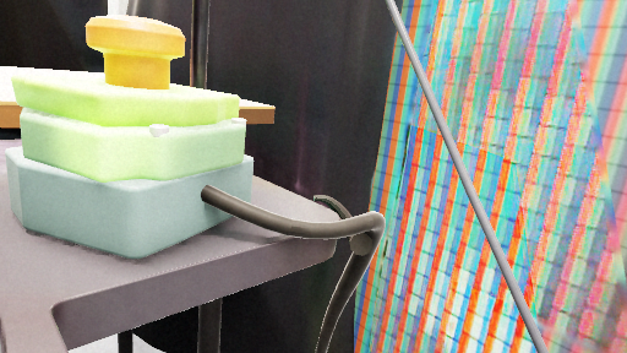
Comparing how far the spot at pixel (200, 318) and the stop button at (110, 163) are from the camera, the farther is the spot at pixel (200, 318).
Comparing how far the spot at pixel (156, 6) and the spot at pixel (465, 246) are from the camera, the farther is the spot at pixel (156, 6).
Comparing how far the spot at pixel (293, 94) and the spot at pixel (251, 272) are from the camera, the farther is the spot at pixel (293, 94).
